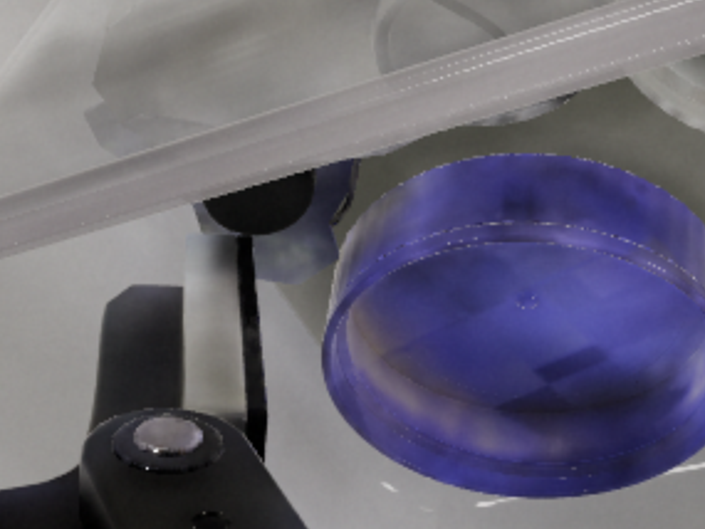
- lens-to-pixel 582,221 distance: 6.1 inches
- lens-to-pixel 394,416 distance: 7.0 inches
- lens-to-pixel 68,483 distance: 4.8 inches
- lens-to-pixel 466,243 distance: 6.0 inches
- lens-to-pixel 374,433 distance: 7.0 inches
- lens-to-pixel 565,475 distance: 7.1 inches
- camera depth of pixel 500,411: 7.4 inches
